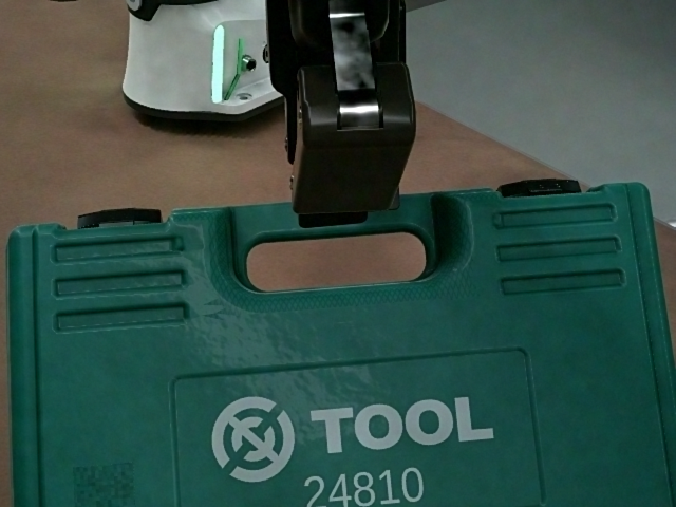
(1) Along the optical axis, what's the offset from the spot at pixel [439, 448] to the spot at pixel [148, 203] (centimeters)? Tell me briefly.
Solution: The spot at pixel [148, 203] is farther by 54.8 cm.
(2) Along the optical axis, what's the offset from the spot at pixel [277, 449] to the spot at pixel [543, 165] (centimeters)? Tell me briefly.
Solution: The spot at pixel [543, 165] is farther by 60.6 cm.
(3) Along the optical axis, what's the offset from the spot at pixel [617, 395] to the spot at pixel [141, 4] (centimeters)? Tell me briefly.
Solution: The spot at pixel [141, 4] is farther by 61.3 cm.
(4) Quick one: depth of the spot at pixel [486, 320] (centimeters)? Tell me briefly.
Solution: It's about 65.5 cm away.
